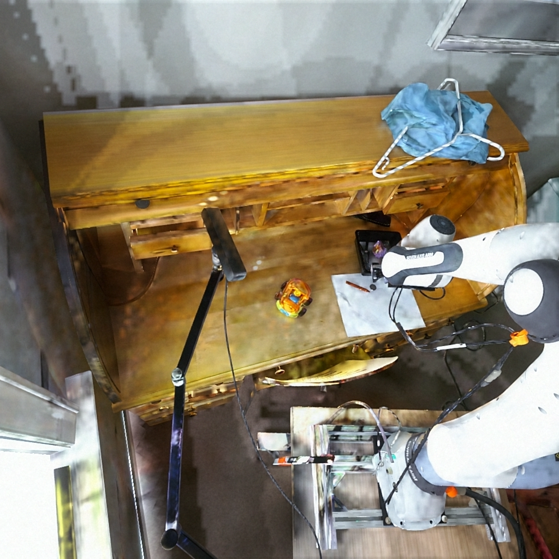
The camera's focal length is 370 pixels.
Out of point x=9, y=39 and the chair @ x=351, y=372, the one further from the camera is the chair @ x=351, y=372.
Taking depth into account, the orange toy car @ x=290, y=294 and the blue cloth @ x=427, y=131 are 57.6 cm apart.
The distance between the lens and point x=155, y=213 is 78.6 cm.
